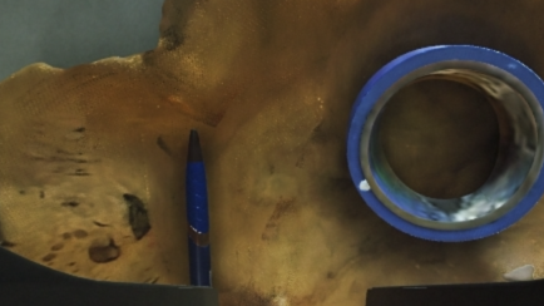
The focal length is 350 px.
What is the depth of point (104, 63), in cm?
14.2
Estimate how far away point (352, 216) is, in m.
0.205
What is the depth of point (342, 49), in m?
0.178
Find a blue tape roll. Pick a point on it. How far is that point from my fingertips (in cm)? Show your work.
Where the fingertips would meet: pixel (292, 304), depth: about 9.2 cm
Blue tape roll: pixel (522, 94), depth: about 15.5 cm
Forward = object depth - fingertip depth = 15.5 - 9.2 = 6.3 cm
Right of the fingertips: about 10.4 cm
Down from the fingertips: about -6.1 cm
Total distance = sqrt(forward^2 + right^2 + down^2) = sqrt(6.3^2 + 10.4^2 + (-6.1)^2) = 13.6 cm
